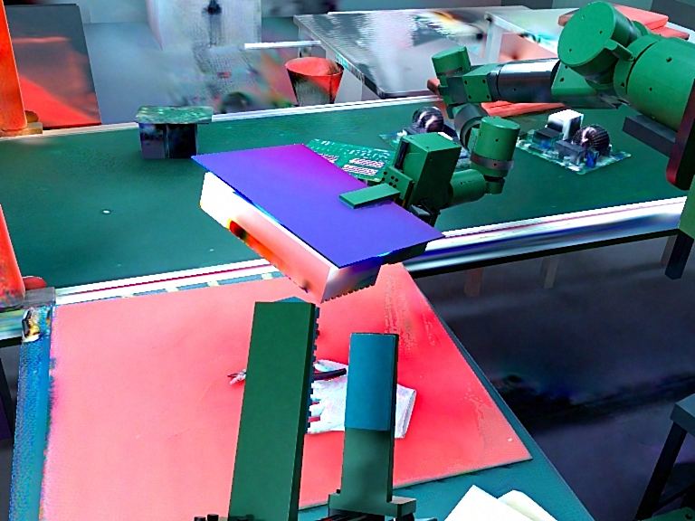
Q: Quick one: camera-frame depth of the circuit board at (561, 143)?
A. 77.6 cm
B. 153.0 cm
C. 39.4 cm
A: B
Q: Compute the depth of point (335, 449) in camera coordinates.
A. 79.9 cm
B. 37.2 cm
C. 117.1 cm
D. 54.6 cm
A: A
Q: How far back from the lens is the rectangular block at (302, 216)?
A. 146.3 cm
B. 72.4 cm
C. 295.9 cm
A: B
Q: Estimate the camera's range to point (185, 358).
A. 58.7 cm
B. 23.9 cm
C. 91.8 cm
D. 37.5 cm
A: C
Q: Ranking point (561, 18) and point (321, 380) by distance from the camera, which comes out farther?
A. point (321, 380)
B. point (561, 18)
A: B
